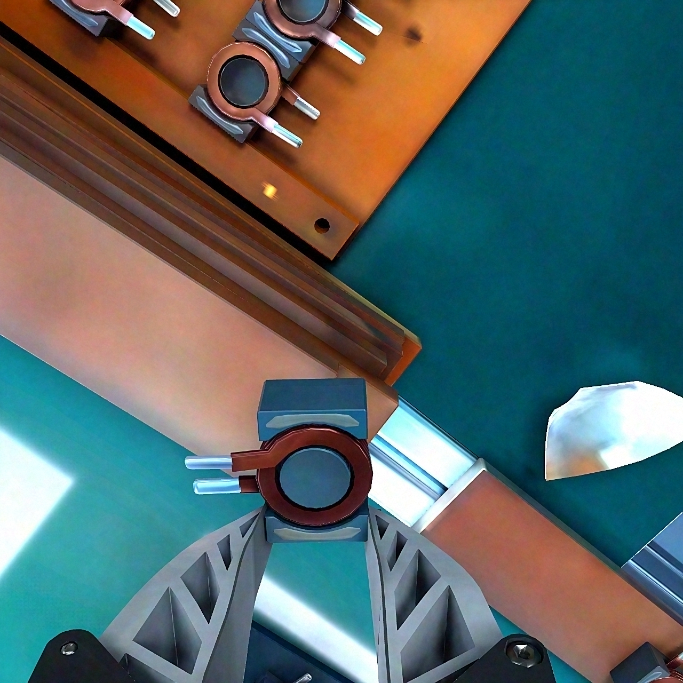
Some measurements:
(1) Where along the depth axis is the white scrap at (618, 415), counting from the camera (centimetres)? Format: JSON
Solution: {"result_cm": 29}
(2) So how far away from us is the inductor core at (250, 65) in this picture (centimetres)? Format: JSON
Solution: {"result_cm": 25}
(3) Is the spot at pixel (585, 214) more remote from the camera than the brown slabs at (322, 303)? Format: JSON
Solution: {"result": true}
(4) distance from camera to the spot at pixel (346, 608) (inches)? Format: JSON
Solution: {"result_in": 14}
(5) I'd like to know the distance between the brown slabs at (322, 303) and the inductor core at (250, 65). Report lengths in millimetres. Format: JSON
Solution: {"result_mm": 82}
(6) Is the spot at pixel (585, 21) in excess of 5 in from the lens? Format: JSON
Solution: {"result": true}
